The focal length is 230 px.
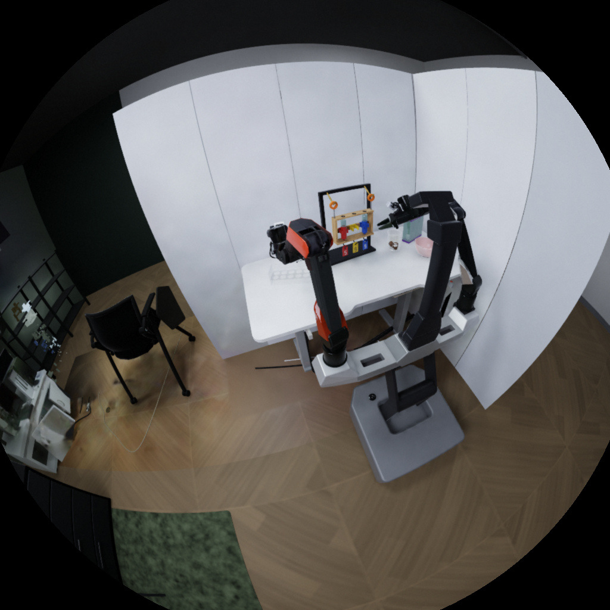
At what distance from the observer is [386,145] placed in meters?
1.032

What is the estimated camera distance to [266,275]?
1162 millimetres

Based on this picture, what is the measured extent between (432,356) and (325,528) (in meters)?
1.047

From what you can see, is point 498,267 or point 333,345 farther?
point 498,267

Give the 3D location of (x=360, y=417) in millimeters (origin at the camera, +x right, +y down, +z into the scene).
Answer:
(292, 598, 1095)

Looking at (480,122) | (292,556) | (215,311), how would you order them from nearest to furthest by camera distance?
(480,122) < (292,556) < (215,311)

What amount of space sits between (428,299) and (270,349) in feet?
4.408

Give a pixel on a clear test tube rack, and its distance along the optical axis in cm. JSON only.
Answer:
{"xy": [294, 278], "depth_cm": 105.2}

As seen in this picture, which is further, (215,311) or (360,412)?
(215,311)

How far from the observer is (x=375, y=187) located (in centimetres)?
119.6

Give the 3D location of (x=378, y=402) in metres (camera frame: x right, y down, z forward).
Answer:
(0.405, 0.539, 1.142)

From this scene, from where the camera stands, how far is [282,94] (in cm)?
75.2

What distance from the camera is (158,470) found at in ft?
3.426

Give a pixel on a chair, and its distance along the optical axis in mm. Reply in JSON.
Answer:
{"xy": [121, 324], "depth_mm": 1146}

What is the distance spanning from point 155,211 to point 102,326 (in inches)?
34.80

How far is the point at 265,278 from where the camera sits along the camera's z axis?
114.2 centimetres

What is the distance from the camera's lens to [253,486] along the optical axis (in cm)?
100.3

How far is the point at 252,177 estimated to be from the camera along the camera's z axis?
987mm

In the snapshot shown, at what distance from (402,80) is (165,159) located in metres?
1.335
